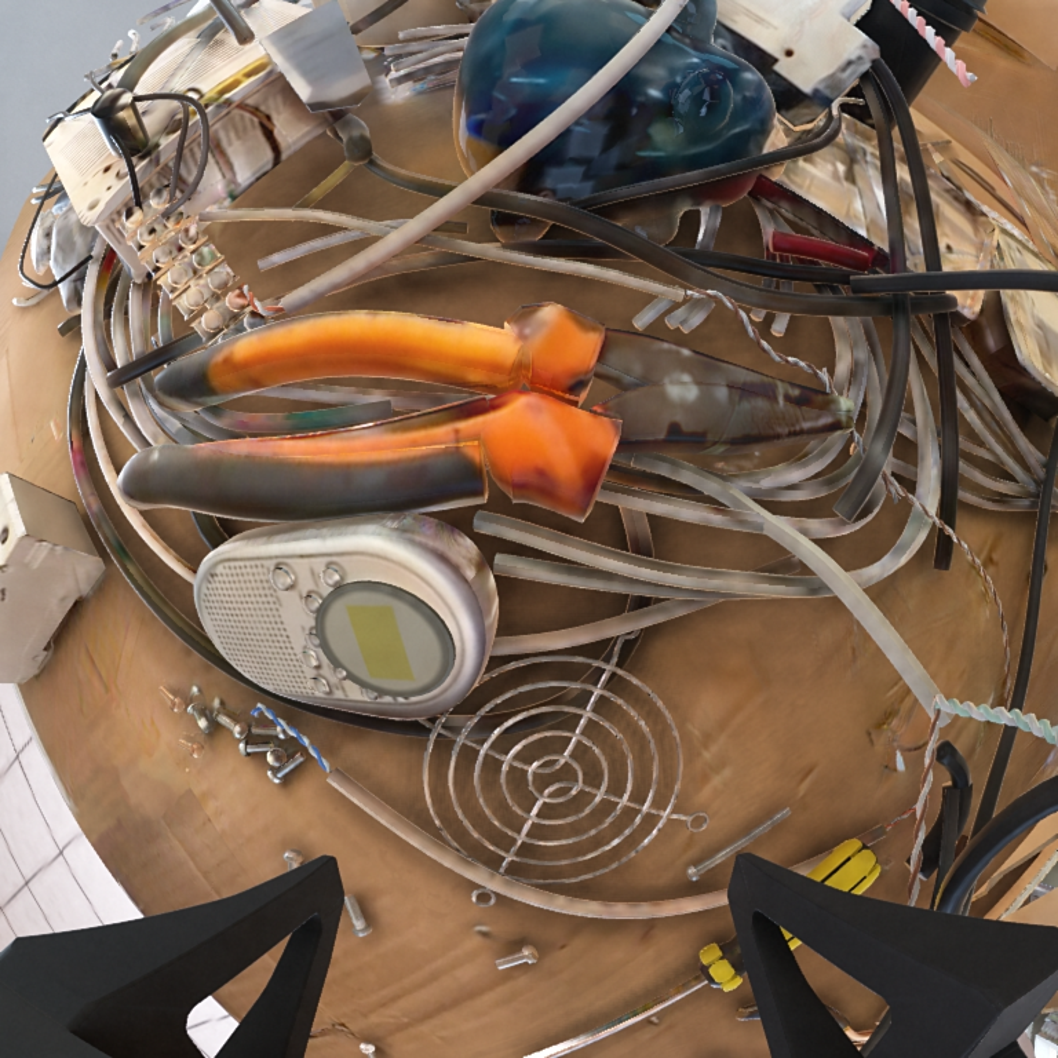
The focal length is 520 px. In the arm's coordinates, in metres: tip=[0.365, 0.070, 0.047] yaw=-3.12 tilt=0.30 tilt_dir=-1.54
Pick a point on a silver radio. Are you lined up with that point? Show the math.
Silver radio: at (401, 655)
Going straight down, the gripper lands at: (535, 818)
Error right in the image ≈ -0.032 m
Error up in the image ≈ 0.054 m
Image right, in the arm's axes = (cos(yaw), sin(yaw)) = (cos(-3.12), sin(-3.12)) = (-1.000, -0.022)
Image up, in the arm's axes = (-sin(yaw), cos(yaw)) = (0.022, -1.000)
Move = error right × image right + error up × image up = -0.032 × (-1.000, -0.022) + 0.054 × (0.022, -1.000) = (0.033, -0.053) m
New position = tip + move = (0.365, 0.070) + (0.033, -0.053) = (0.398, 0.017) m
Distance to move = √(0.033² + (-0.053)²) = 0.062 m
Lined up (within 0.02 m)? 0.062 ≥ 0.02, so no
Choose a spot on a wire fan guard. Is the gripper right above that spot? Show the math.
Wire fan guard: at (621, 638)
Going straight down, the gripper lands at: (535, 818)
Error right in the image ≈ 0.026 m
Error up in the image ≈ 0.058 m
Image right, in the arm's axes = (cos(yaw), sin(yaw)) = (cos(-3.12), sin(-3.12)) = (-1.000, -0.022)
Image up, in the arm's axes = (-sin(yaw), cos(yaw)) = (0.022, -1.000)
Move = error right × image right + error up × image up = 0.026 × (-1.000, -0.022) + 0.058 × (0.022, -1.000) = (-0.025, -0.059) m
New position = tip + move = (0.365, 0.070) + (-0.025, -0.059) = (0.340, 0.011) m
Distance to move = √((-0.025)² + (-0.059)²) = 0.064 m
Lined up (within 0.02 m)? 0.064 ≥ 0.02, so no
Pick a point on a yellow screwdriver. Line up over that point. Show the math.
Yellow screwdriver: at (723, 956)
Going straight down, the gripper lands at: (535, 818)
Error right in the image ≈ 0.062 m
Error up in the image ≈ -0.053 m
Image right, in the arm's axes = (cos(yaw), sin(yaw)) = (cos(-3.12), sin(-3.12)) = (-1.000, -0.022)
Image up, in the arm's axes = (-sin(yaw), cos(yaw)) = (0.022, -1.000)
Move = error right × image right + error up × image up = 0.062 × (-1.000, -0.022) + (-0.053) × (0.022, -1.000) = (-0.063, 0.052) m
New position = tip + move = (0.365, 0.070) + (-0.063, 0.052) = (0.302, 0.122) m
Distance to move = √((-0.063)² + 0.052²) = 0.082 m
Lined up to begin with (within 0.02 m)? 0.082 ≥ 0.02, so no
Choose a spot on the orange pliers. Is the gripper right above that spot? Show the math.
Orange pliers: at (550, 336)
Going straight down, the gripper lands at: (535, 818)
Error right in the image ≈ 0.004 m
Error up in the image ≈ 0.128 m
Image right, in the arm's axes = (cos(yaw), sin(yaw)) = (cos(-3.12), sin(-3.12)) = (-1.000, -0.022)
Image up, in the arm's axes = (-sin(yaw), cos(yaw)) = (0.022, -1.000)
Move = error right × image right + error up × image up = 0.004 × (-1.000, -0.022) + 0.128 × (0.022, -1.000) = (-0.001, -0.128) m
New position = tip + move = (0.365, 0.070) + (-0.001, -0.128) = (0.364, -0.058) m
Distance to move = √((-0.001)² + (-0.128)²) = 0.128 m
Lined up (within 0.02 m)? 0.128 ≥ 0.02, so no
